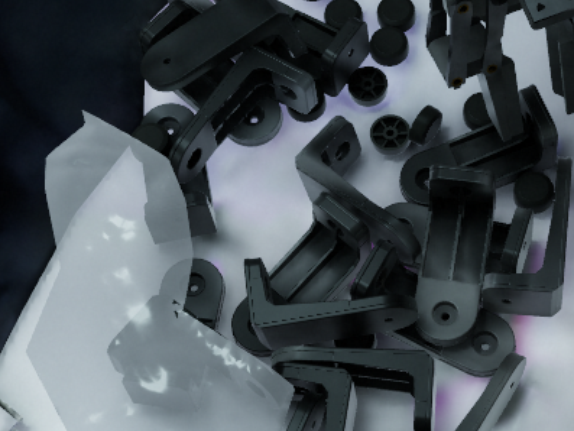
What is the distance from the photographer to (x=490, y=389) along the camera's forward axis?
0.882 metres

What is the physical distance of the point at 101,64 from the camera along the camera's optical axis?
1.016 m

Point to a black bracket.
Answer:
[396, 307]

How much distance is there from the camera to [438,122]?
976 mm

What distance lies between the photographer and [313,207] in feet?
3.077

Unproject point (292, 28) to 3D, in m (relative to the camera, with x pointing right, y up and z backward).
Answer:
(0.003, 0.104, -0.976)

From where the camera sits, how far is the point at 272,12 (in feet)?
3.168

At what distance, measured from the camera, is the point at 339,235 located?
0.941 metres

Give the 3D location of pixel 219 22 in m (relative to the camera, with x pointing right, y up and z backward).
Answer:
(-0.038, 0.107, -0.976)

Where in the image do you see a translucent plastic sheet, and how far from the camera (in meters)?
(146, 386), 0.887 meters

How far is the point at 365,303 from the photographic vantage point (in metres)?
0.897

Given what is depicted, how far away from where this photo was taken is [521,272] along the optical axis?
3.075 ft
